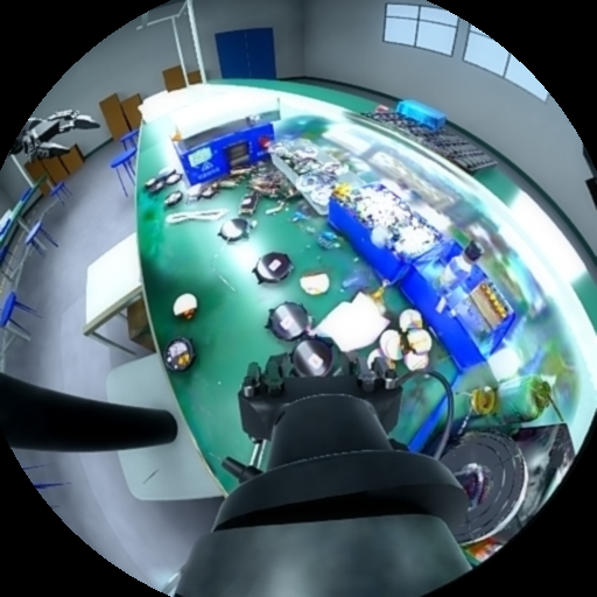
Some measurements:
**Question:** Camera distance of the hot plate at (216, 147)?
(A) 355 mm
(B) 915 mm
(C) 570 mm
**Answer:** A

**Question:** What's the camera's distance to the blue parts bin at (371, 241)?
(A) 264 mm
(B) 162 mm
(C) 61 mm
(D) 99 mm
**Answer:** A

**Question:** Is the spot at pixel (145, 393) further away from the camera than the white paper sheet at (364, 322)?
(A) No
(B) Yes
**Answer:** B

